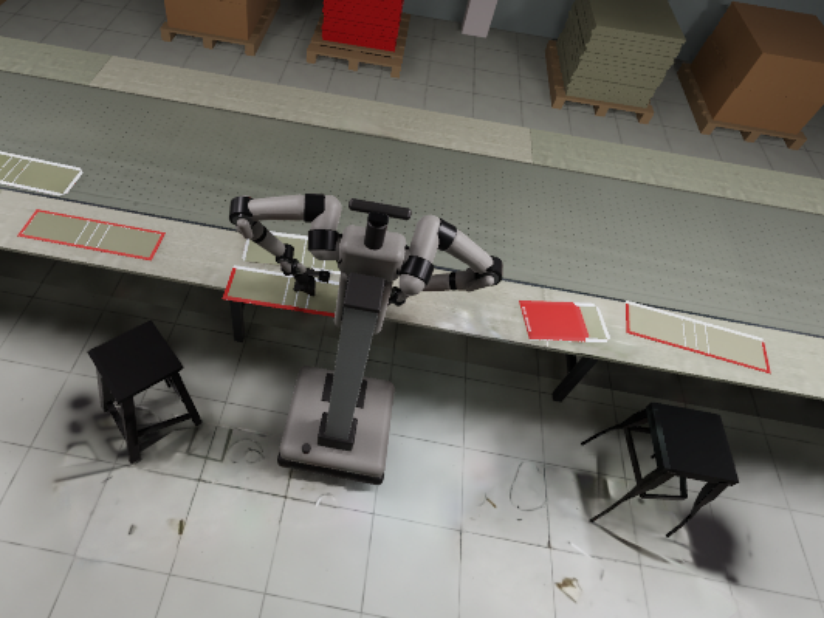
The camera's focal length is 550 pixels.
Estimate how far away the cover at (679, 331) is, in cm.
208.5
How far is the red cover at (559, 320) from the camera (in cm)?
225.4
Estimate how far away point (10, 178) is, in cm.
238.2
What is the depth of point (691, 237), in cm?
255.2
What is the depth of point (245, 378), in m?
2.81
